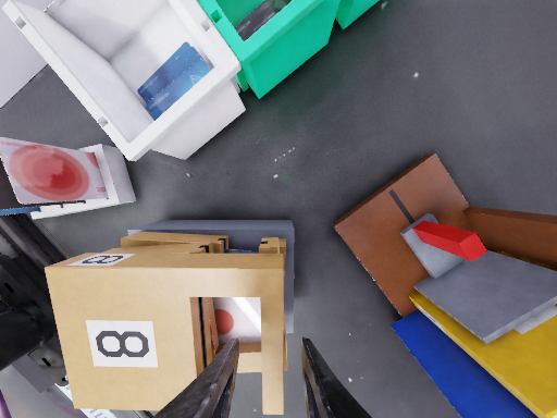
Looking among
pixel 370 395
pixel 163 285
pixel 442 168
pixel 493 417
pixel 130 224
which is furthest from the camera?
pixel 370 395

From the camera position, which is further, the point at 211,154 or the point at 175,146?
the point at 211,154

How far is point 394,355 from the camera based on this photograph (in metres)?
0.248

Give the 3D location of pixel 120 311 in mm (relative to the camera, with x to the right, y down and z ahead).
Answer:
(-106, 69, 110)

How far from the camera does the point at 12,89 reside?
9.98 inches

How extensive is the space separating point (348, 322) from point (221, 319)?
19.4 centimetres

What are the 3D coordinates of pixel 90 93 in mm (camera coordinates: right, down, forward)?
(-152, -94, 133)

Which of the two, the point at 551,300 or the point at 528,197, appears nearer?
the point at 551,300

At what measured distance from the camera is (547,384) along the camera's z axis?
112 millimetres

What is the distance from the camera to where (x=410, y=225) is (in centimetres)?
20.4

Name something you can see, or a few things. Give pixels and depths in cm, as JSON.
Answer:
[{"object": "book rack", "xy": [401, 231], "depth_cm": 20.6}, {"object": "blue volume", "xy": [445, 357], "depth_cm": 16.9}, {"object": "red patterned card", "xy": [34, 185], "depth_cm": 14.2}, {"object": "tan box", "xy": [116, 363], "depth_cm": 11.5}]

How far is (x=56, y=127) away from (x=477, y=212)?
1.733ft

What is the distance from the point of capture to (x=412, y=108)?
0.659 feet

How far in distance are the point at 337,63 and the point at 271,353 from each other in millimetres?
294

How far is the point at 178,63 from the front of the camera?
194 mm

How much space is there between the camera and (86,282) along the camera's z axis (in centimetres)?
10.7

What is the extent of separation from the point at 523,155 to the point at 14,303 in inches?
27.18

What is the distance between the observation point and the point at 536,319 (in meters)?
0.136
